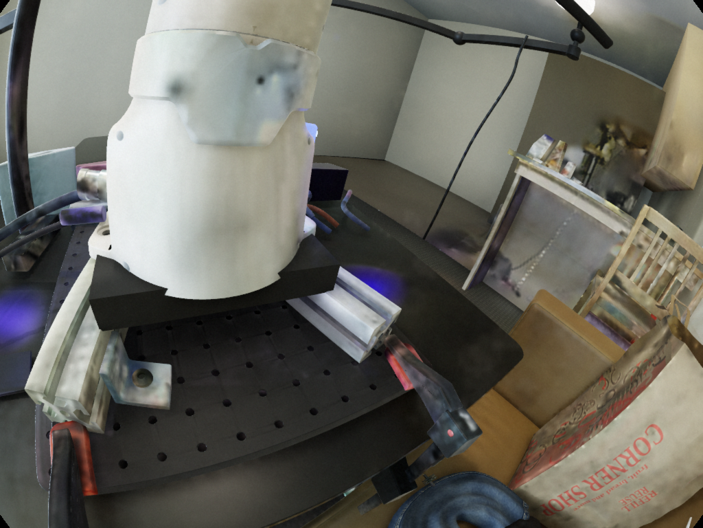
> Give me the range from the camera to the wooden seat seen at [636, 317]. Give it in metres. No need to be exact. Answer in JSON.
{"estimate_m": 0.88}
> Which one is deeper in the image, pixel [28, 261] or pixel [62, 259]? Answer in JSON.
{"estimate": "pixel [62, 259]"}
> What's the range from the camera to pixel [626, 388] (metres)? No need to be exact. Answer in JSON.
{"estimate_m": 0.31}
> checking depth order, pixel [150, 84] or pixel [408, 336] nearer the camera? Answer in JSON.
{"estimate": "pixel [150, 84]"}
> Compute the depth of pixel [274, 447] in camera coordinates. Give it in metres. No need to be exact. Answer in JSON.
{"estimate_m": 0.15}
> What's the spatial distance between the wooden seat seen at [636, 317] and pixel [426, 293] (metres)? No need to be exact. Answer in JSON.
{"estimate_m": 1.31}
> Give me the range from the camera to pixel [426, 293]. Give it in metres. No need to be exact. Answer in JSON.
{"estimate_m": 0.37}
